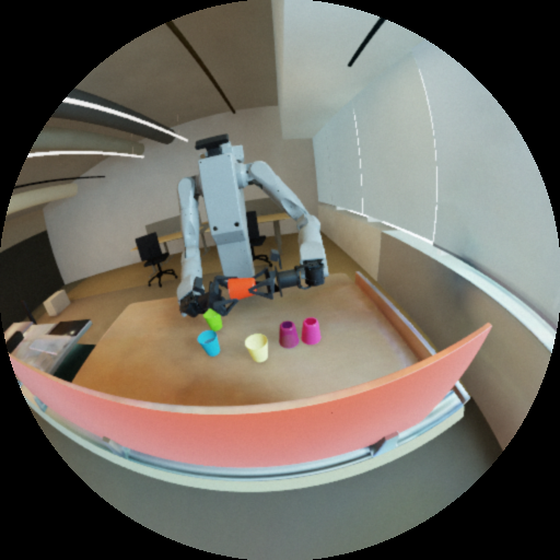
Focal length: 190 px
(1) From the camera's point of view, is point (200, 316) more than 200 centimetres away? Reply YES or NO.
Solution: NO
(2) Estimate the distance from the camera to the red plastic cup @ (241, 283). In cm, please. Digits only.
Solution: 60.1
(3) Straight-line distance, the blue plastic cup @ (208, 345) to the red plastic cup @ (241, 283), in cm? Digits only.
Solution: 26.0
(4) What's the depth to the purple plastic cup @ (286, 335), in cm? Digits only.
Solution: 66.6
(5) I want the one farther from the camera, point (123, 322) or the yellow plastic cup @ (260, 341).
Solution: point (123, 322)
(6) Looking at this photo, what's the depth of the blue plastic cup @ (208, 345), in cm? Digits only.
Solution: 63.4
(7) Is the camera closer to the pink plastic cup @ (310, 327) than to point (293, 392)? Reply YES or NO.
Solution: NO
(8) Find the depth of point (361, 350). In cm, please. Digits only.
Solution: 62.2
